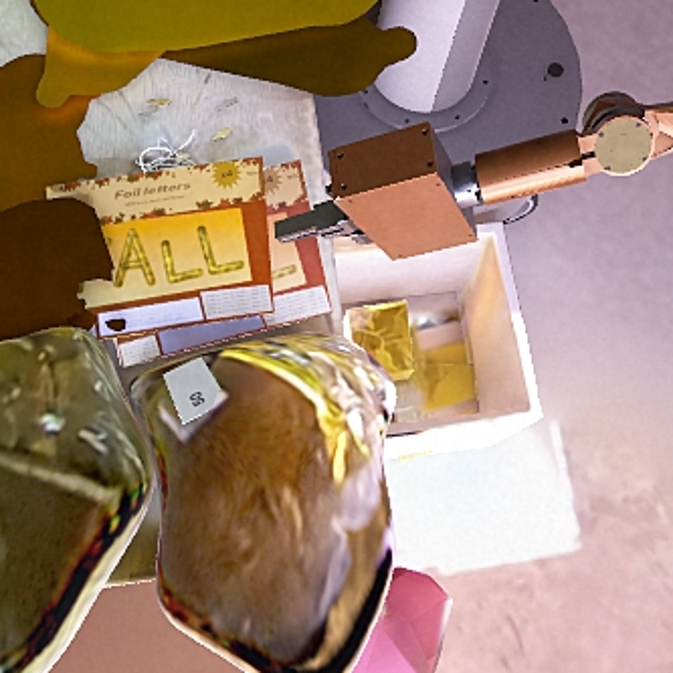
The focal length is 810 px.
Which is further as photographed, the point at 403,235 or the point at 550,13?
the point at 550,13

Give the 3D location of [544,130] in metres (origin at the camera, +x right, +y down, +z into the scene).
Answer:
(0.355, -0.351, 1.380)

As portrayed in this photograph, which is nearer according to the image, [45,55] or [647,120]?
[647,120]

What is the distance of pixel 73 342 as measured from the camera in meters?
0.689

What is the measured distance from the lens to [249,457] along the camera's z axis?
2.191ft

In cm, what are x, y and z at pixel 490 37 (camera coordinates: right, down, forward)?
(27.0, -52.6, 142.3)

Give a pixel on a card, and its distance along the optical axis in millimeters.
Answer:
(184, 245), 760 millimeters

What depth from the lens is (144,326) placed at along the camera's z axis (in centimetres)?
73.8

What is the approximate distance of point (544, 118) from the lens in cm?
138.6

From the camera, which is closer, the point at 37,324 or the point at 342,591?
the point at 342,591

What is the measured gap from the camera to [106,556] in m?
0.653

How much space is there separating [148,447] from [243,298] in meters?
0.159

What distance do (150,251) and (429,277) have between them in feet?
2.745

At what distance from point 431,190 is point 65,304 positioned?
335mm

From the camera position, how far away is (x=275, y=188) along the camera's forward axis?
779mm

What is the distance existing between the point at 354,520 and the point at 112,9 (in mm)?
569

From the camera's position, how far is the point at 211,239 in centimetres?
76.2

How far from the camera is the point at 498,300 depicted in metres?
1.353
